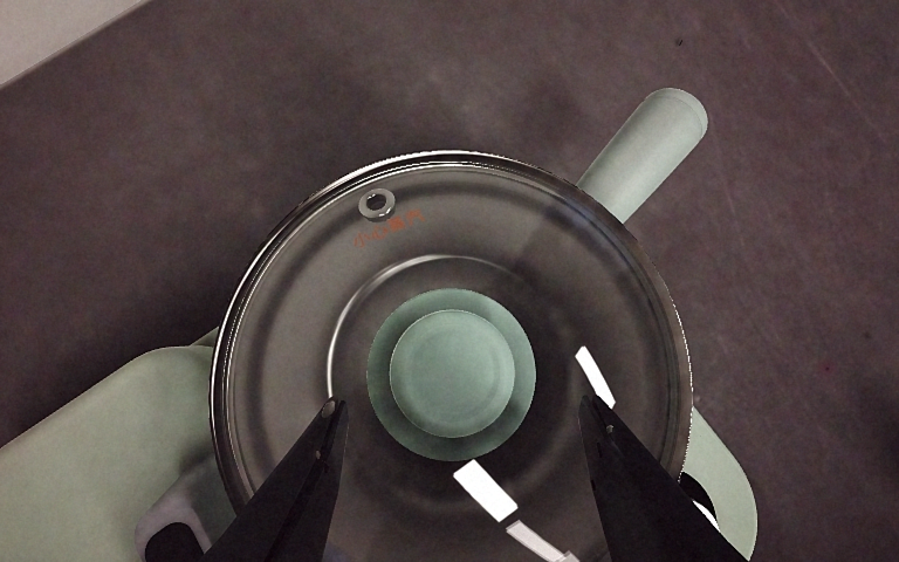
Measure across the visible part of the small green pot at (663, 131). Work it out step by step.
True size ≈ 3.0 cm
Edges: (619, 128), (671, 171)
Size in the image = √((671 − 619)² + (171 − 128)²) = 67 px
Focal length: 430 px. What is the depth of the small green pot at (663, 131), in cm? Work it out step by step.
Distance from the camera = focal length × true size / size in the image = 430 × 3.0 / 67 = 19.3 cm
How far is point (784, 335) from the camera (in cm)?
29.1
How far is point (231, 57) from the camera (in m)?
0.33
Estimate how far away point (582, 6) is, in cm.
34.3
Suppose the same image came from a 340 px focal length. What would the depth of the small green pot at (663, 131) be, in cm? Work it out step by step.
Distance from the camera = focal length × true size / size in the image = 340 × 3.0 / 67 = 15.2 cm
